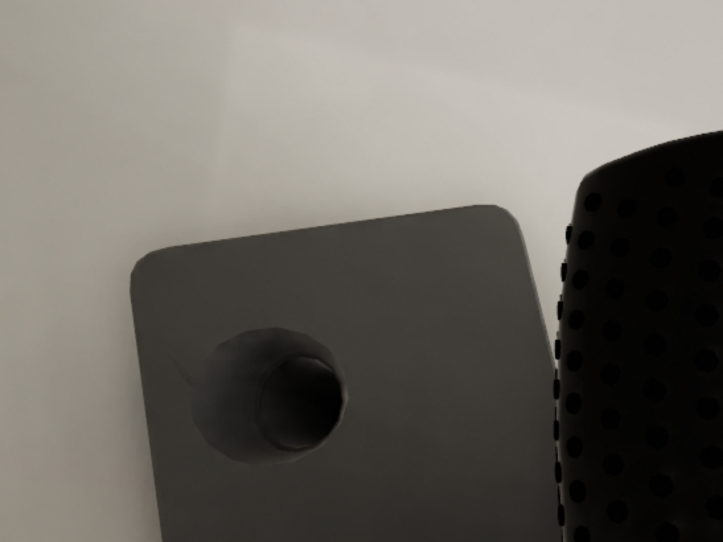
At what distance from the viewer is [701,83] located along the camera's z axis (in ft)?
0.53

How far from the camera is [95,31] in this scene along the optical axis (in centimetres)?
15.7

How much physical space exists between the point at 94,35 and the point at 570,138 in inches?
3.36

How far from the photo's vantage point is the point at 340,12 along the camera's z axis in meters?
0.16

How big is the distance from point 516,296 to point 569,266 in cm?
6.3

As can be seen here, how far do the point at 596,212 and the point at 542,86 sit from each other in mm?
121

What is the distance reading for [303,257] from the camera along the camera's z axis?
4.13 inches

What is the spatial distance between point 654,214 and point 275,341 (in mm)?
70

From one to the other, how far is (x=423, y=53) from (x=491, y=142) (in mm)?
21

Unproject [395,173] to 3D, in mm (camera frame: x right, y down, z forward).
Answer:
(6, -17, 151)

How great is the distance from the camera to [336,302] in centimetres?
10.3

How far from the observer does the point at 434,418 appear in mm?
100

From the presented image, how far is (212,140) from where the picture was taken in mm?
151

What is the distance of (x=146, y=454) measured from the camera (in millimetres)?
134

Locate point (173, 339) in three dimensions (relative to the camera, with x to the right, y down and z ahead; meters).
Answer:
(-0.021, 0.008, 0.101)

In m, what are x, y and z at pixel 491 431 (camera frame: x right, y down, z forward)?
(0.015, 0.019, 0.100)

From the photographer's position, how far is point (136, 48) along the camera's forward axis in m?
0.16
